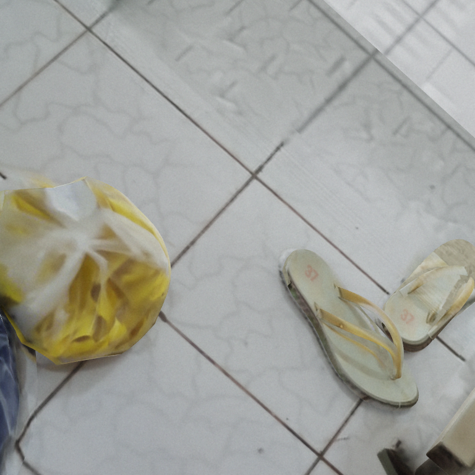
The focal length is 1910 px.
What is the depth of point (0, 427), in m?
2.212
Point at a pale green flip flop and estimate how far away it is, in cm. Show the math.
Pixel: (349, 342)
Edges: (308, 249), (402, 410)
Apparent size = sqrt((402 - 308)^2 + (410 - 249)^2) = 186 px
Physical size: about 26.0 cm
Distance = focal length * physical size / apparent size = 1910 * 26.0 / 186 = 267.0 cm
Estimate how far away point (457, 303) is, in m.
2.699
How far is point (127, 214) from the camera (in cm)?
239.2
